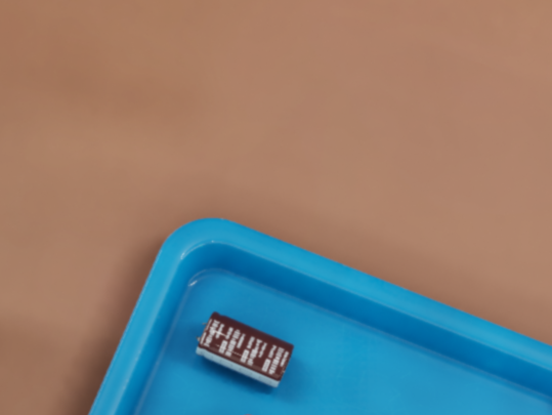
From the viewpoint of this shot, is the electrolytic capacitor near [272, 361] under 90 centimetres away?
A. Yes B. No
B
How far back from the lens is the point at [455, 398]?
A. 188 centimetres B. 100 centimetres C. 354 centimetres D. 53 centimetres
A
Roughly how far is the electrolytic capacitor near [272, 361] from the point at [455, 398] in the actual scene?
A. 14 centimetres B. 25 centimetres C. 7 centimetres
A
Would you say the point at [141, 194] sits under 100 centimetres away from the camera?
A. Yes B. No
B
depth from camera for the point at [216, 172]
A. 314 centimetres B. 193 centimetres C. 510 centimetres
B
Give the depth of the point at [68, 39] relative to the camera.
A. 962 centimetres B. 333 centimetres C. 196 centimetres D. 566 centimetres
C
